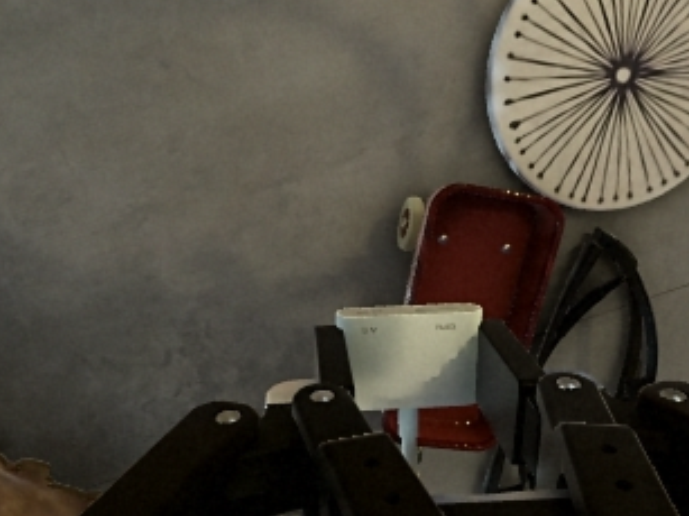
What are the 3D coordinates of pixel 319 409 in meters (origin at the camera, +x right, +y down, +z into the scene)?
(-0.005, 0.029, 0.116)

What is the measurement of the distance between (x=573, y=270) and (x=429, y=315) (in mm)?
133

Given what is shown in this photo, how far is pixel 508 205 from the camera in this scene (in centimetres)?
23.8

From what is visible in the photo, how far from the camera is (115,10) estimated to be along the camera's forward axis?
23.0 centimetres

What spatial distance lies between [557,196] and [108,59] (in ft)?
0.584

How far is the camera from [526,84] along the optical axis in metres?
0.248

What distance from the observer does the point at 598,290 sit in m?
0.268

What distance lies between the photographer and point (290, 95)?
0.245 m

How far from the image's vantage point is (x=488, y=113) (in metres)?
0.254

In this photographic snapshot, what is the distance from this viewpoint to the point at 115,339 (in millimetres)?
257

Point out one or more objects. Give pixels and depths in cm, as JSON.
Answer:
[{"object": "black sunglasses", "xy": [638, 362], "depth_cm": 28.2}, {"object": "white adapter cable", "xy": [443, 342], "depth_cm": 16.2}, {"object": "white round disc", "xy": [575, 57], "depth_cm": 24.8}]

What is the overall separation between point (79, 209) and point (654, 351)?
22.9 cm

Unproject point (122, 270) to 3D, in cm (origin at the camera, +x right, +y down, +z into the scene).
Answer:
(-8.9, 0.6, 25.1)

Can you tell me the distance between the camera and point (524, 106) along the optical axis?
0.250 meters
